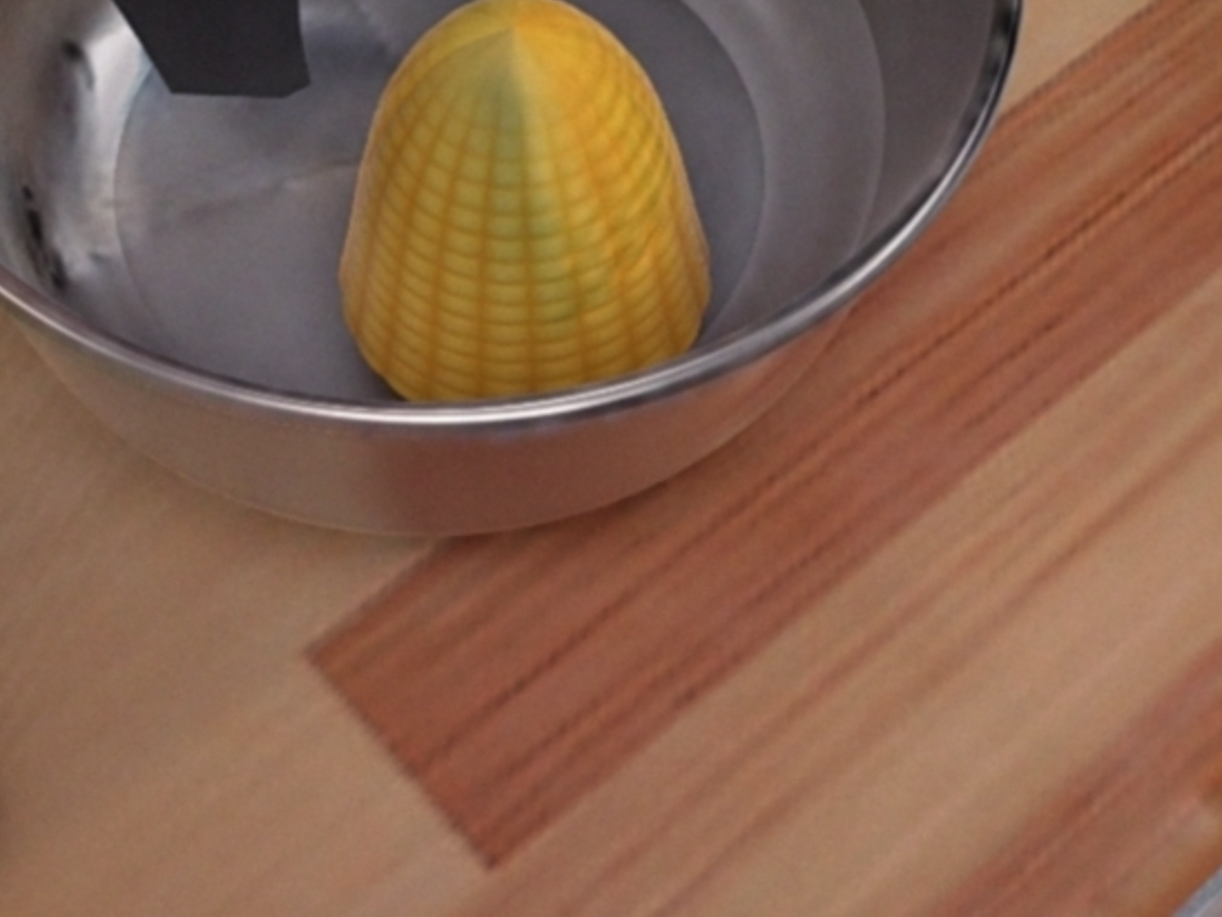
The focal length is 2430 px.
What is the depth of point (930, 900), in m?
0.23
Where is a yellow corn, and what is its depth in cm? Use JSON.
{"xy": [489, 246], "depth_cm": 23.7}
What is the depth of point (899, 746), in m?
0.24
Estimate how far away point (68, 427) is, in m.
0.26
